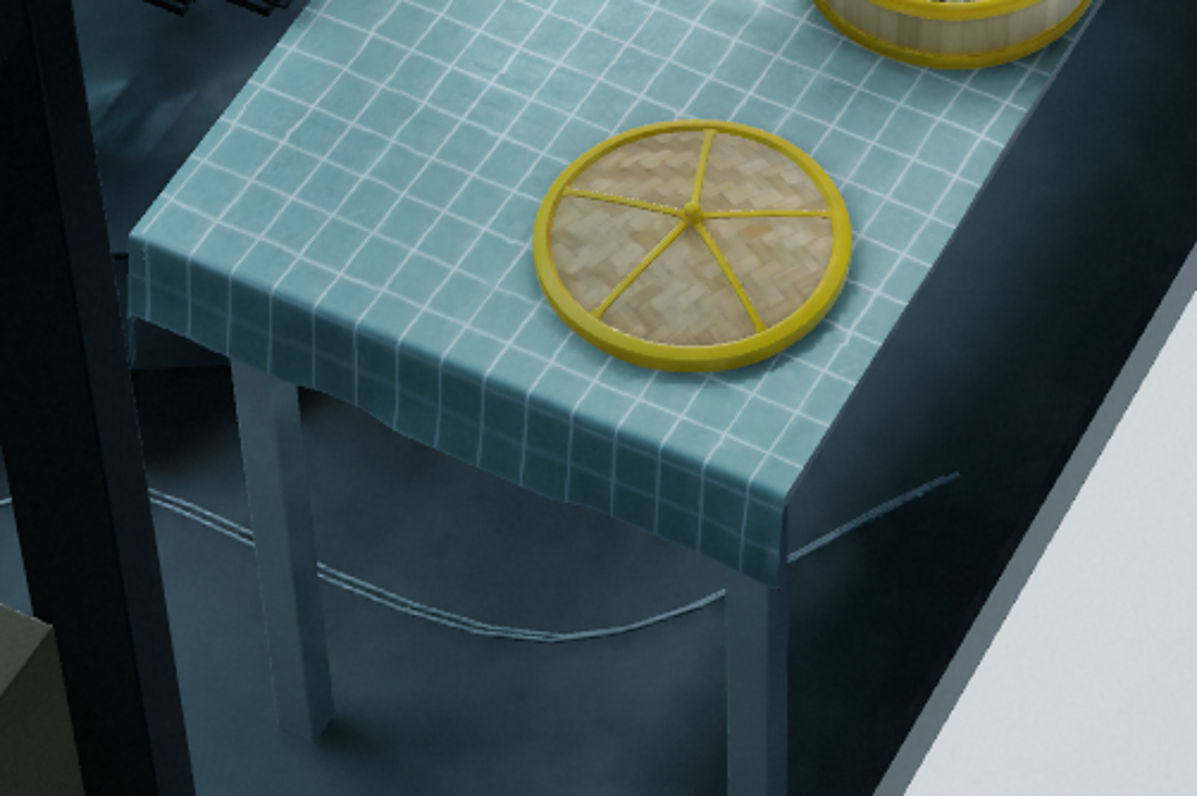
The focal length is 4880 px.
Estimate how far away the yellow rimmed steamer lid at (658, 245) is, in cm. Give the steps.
Physical size ≈ 25.9 cm
Opposite edges: (532, 245), (851, 245)
Size in pixels = 851 - 532 = 319 px
Distance from the camera = focal length · physical size / size in pixels = 4880 · 25.9 / 319 = 396.2 cm
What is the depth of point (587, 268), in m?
3.941
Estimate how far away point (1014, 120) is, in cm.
407.0
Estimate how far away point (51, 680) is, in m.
2.989
